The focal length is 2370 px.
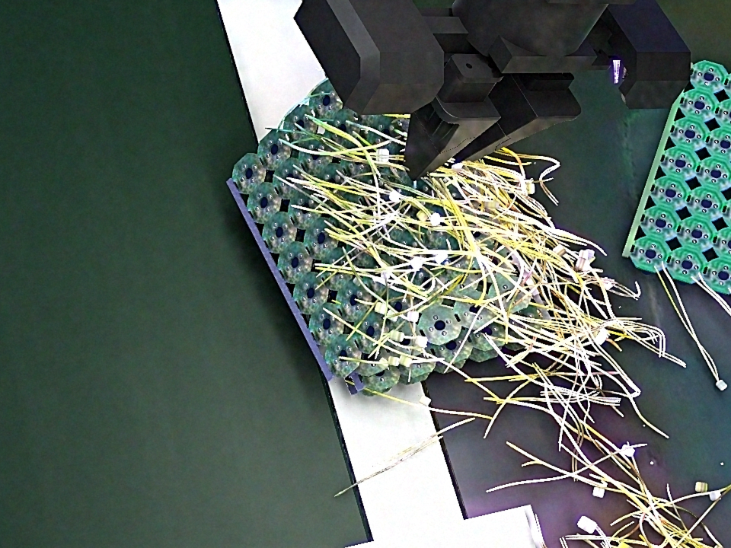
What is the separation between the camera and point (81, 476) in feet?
3.617

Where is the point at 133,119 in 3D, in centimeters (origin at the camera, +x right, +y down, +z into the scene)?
(-11.8, -7.9, 120.3)

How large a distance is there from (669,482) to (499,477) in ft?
0.263

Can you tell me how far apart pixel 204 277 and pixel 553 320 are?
0.562 ft

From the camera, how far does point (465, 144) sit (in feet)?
3.415

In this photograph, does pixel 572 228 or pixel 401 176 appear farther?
pixel 572 228

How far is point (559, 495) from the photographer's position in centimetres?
110.3

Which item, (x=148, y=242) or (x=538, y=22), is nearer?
(x=538, y=22)

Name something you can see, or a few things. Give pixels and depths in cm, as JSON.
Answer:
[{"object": "green board", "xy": [700, 238], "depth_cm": 115.3}, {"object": "circuit board", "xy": [390, 157], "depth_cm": 109.0}]

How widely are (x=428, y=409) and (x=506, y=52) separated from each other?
199mm

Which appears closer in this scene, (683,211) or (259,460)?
(259,460)

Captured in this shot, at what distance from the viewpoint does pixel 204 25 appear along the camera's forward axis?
4.046 ft

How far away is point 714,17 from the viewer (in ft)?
4.080

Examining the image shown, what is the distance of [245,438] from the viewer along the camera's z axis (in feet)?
3.656

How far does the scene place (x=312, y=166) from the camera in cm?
111.7

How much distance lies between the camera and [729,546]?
109.2 centimetres

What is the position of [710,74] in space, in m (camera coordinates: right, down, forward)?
(0.176, -0.102, 1.203)

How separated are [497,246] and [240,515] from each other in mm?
177
